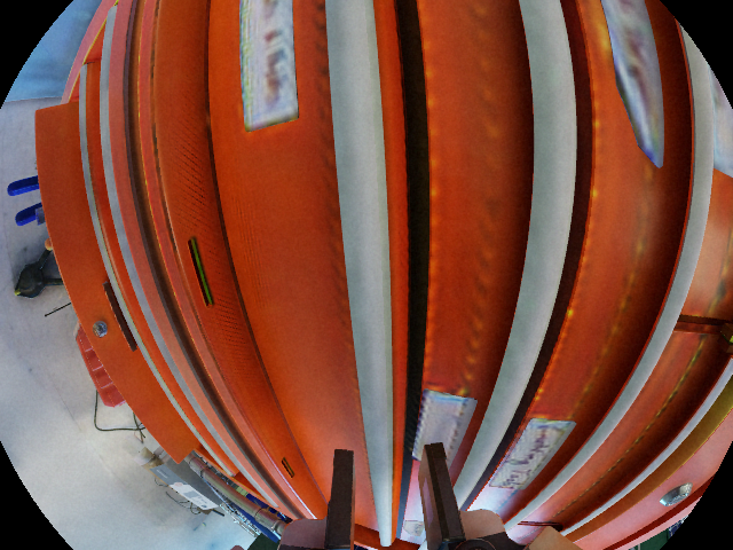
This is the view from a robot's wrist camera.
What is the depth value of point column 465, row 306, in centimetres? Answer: 8.3 centimetres
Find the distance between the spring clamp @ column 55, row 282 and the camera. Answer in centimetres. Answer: 33.1 centimetres
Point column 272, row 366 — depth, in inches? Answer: 5.7 inches
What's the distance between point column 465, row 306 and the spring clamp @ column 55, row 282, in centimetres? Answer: 76.1 centimetres
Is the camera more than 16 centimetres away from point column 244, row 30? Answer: no
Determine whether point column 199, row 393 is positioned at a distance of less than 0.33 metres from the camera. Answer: yes
